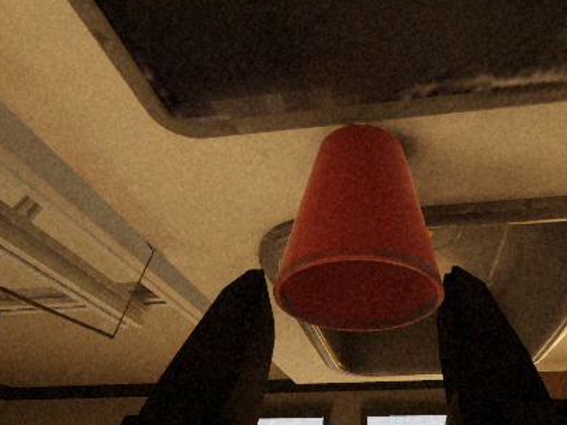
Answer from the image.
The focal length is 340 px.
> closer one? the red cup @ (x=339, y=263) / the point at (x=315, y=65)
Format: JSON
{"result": "point at (x=315, y=65)"}
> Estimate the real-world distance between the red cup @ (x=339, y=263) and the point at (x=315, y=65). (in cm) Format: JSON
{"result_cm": 6.2}
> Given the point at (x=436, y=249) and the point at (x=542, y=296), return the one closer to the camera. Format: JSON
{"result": "point at (x=542, y=296)"}
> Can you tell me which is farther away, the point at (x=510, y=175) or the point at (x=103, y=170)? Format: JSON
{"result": "point at (x=103, y=170)"}
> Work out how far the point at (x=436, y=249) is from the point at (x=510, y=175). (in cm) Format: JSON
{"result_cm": 17.7}
